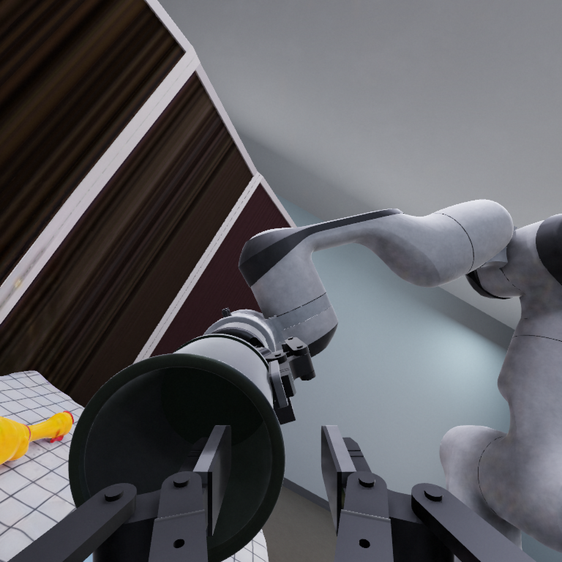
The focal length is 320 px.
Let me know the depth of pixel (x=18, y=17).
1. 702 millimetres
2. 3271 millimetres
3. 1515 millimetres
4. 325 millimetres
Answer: 1.
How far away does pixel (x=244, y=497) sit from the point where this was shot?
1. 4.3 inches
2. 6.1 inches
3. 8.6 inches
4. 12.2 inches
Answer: 2.
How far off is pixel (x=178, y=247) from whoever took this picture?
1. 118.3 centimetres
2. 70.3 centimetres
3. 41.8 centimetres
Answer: 1.
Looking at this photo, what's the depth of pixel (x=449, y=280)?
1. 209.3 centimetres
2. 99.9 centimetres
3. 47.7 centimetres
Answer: 3.
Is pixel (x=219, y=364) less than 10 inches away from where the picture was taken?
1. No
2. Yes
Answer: 2.
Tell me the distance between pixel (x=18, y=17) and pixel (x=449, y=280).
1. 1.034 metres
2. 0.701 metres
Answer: 1.
